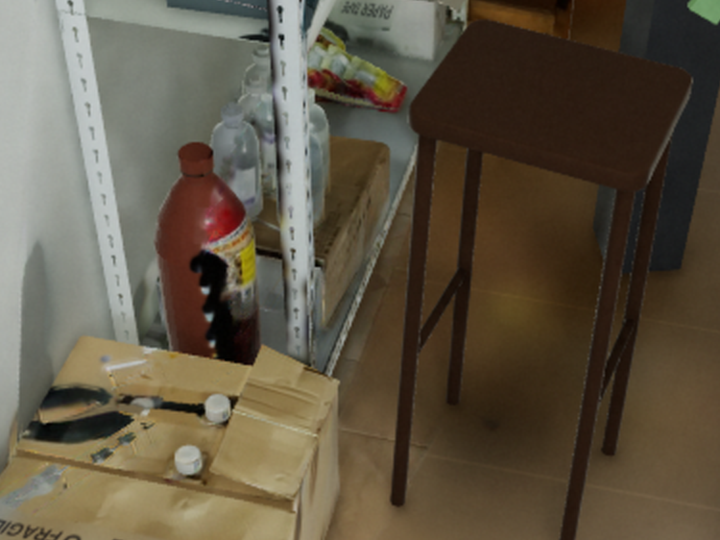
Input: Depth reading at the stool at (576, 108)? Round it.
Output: It's roughly 1.6 metres from the lens.
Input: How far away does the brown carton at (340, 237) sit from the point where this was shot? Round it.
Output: Approximately 2.2 metres.
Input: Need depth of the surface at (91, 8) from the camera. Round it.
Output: The surface at (91, 8) sits about 1.7 metres away.
